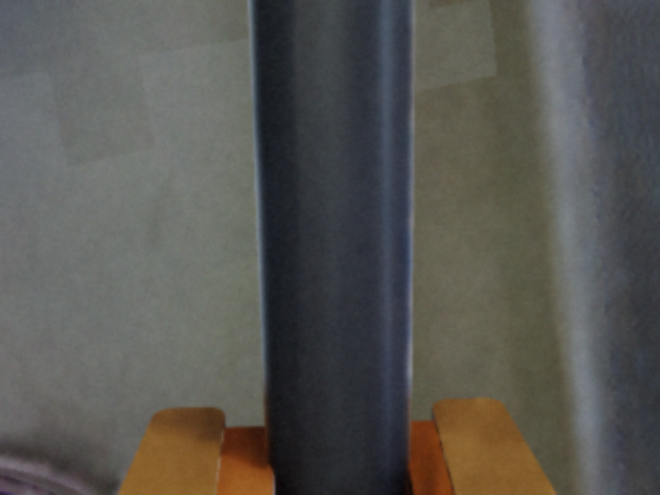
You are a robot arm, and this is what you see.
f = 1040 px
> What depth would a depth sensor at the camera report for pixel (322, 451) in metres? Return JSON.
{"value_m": 0.055}
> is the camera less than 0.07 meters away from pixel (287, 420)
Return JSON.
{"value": true}
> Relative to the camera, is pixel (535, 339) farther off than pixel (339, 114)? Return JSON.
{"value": true}
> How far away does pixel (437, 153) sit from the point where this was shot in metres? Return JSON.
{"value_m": 0.218}
